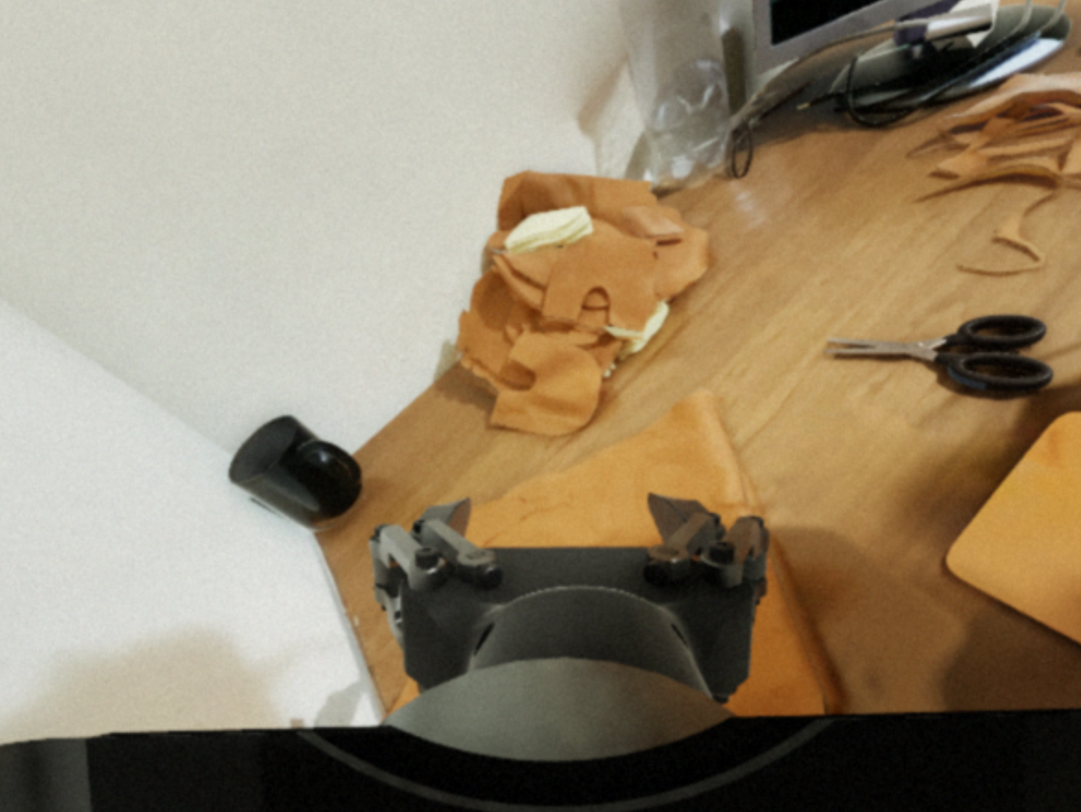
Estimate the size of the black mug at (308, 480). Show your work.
Real size ≈ 13.0 cm
Edge pixels: (247, 439), (352, 509)
Size in the image = √((352 − 247)² + (509 − 439)²) = 126 px
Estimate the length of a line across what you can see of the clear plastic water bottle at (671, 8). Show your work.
Real size ≈ 10.0 cm
Edge pixels: (619, 14), (717, 3)
Size in the image = √((717 − 619)² + (14 − 3)²) = 99 px
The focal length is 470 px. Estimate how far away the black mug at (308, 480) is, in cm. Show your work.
Distance = focal length × real size ÷ size in the image = 470 × 13.0 ÷ 126 = 48.5 cm
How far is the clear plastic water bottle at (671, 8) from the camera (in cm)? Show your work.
Distance = focal length × real size ÷ size in the image = 470 × 10.0 ÷ 99 = 47.5 cm
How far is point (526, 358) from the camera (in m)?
0.471
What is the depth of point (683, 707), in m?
0.048
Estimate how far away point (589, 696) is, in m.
0.046
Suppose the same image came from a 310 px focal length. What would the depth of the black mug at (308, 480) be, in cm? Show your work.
Distance = focal length × real size ÷ size in the image = 310 × 13.0 ÷ 126 = 32.0 cm
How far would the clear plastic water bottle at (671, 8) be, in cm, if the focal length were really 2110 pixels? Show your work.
Distance = focal length × real size ÷ size in the image = 2110 × 10.0 ÷ 99 = 213.1 cm
